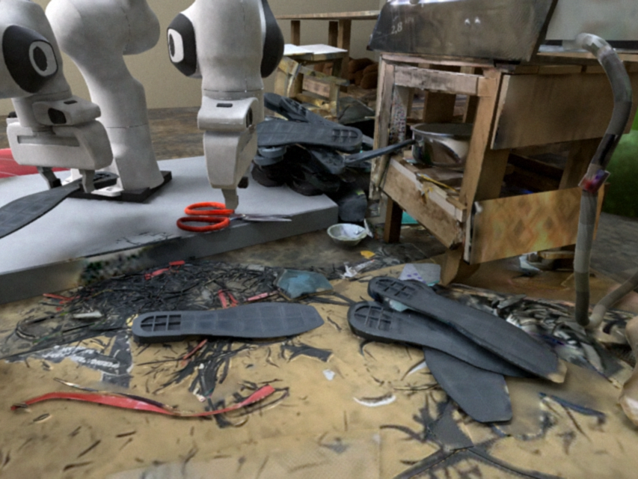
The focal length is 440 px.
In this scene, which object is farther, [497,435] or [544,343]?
[544,343]

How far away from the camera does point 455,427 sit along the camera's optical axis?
0.506 m

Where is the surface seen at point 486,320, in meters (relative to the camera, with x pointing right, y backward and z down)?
(0.244, -0.652, 0.119)

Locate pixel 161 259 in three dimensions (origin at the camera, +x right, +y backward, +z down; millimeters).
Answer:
(-298, -807, 37)

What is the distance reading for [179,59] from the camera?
618mm

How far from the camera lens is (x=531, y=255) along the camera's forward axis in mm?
912

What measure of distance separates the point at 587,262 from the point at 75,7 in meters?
0.913

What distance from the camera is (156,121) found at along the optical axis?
2.035 m

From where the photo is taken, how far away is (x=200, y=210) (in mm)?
896

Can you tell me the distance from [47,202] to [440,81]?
66.0 cm

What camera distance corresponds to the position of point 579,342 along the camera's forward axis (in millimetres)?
643

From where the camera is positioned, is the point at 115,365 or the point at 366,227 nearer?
the point at 115,365

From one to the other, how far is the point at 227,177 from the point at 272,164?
48.3cm

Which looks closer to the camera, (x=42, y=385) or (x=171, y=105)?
(x=42, y=385)

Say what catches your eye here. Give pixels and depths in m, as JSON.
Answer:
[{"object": "dark grey shoe sole", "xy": [432, 306], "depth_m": 0.663}, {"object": "grey rubber sole", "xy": [234, 317], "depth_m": 0.661}, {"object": "small steel pot", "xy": [442, 143], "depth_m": 0.813}]

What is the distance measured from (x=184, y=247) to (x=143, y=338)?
25.4cm

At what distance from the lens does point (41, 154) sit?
721mm

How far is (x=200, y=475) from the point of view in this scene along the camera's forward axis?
0.436m
